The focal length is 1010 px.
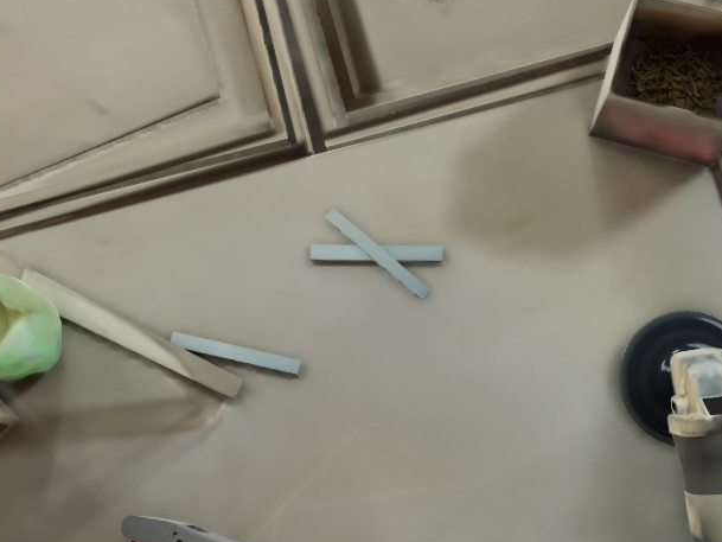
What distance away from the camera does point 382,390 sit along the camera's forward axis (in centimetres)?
91.0

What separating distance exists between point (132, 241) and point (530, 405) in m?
0.40

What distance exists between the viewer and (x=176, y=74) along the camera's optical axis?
101.7cm

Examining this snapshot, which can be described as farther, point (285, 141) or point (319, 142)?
point (319, 142)

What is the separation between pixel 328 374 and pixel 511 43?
1.238ft

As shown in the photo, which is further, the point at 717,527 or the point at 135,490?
the point at 135,490

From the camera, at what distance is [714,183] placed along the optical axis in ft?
3.07

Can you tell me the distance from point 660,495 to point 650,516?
0.068ft

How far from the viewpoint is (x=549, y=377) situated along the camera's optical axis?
90.5 cm

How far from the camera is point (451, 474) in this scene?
890 millimetres

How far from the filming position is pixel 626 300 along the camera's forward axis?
3.007 feet

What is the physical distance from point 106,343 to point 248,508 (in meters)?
0.20

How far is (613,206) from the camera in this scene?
3.074 ft

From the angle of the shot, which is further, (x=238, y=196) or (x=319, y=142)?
(x=319, y=142)

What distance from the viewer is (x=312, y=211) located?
951 mm

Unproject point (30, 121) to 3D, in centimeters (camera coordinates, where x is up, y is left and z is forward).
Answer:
(15.0, 33.3, 101.5)

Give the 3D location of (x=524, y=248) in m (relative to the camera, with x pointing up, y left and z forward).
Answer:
(0.021, -0.151, 0.932)
